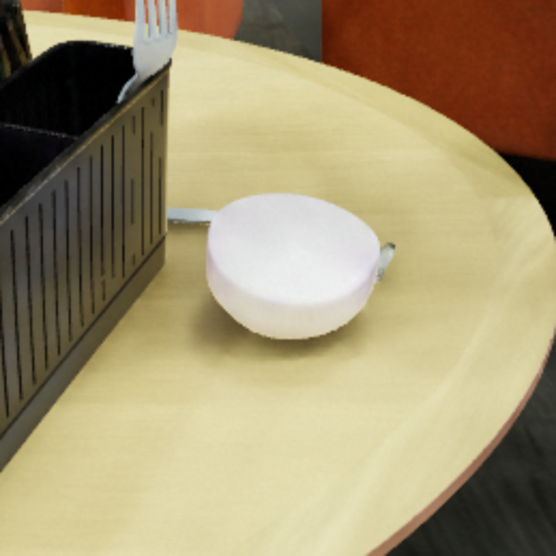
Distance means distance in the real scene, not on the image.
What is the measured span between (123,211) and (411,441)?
0.153 m

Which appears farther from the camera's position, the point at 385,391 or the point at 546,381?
the point at 546,381

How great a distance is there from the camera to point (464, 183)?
1.989 ft

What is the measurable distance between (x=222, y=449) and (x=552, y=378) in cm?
98.4

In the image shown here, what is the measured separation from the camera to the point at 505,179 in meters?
0.611

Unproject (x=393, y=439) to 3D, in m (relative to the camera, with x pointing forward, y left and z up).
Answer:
(0.434, -0.045, -0.062)

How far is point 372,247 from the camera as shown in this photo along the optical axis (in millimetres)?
481

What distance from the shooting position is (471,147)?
644mm

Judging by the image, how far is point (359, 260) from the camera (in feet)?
1.551

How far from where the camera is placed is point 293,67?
74.3cm

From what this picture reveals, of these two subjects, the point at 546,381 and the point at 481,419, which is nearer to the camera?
the point at 481,419

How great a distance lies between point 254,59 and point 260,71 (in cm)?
2.5

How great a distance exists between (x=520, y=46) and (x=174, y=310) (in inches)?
39.40

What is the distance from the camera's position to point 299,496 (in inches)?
16.00

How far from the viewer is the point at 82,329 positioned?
449 millimetres

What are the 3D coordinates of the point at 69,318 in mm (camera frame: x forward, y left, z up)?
(435, 87, -17)

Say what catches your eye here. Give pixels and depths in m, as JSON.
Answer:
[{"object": "white plastic fork", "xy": [162, 48], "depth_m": 0.440}]
